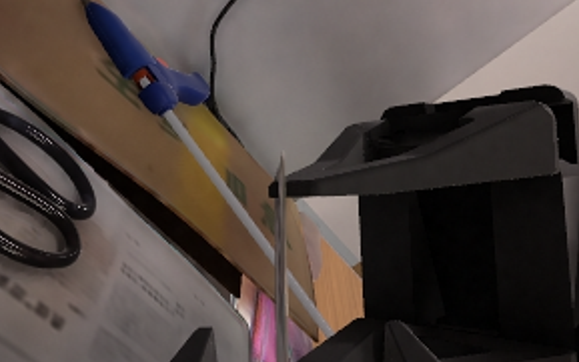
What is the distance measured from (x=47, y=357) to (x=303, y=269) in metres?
0.272

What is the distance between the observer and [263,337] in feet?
2.757

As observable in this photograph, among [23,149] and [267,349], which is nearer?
[23,149]

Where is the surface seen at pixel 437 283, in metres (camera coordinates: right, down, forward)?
(0.052, 0.035, 0.198)

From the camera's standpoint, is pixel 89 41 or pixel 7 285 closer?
pixel 7 285

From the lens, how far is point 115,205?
0.330m

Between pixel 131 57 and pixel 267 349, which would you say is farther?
pixel 267 349

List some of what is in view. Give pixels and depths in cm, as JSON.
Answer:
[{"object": "thin white rod", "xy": [259, 241], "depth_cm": 40.9}, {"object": "blue hot glue gun", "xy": [165, 87], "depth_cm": 41.1}, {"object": "black power cord", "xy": [215, 111], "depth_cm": 51.6}]

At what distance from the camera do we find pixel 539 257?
15.8 centimetres

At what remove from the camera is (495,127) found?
0.140 m

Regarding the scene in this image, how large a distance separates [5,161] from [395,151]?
19.5 cm

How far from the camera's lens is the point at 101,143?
12.91 inches

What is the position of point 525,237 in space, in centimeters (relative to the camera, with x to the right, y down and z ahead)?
(6.7, 1.6, 16.0)

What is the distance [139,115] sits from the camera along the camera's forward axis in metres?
0.389

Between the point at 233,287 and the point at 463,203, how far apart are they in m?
0.246

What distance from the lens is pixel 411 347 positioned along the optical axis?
0.094 m

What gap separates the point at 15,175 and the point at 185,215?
11.4cm

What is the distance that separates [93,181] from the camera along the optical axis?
0.324 metres
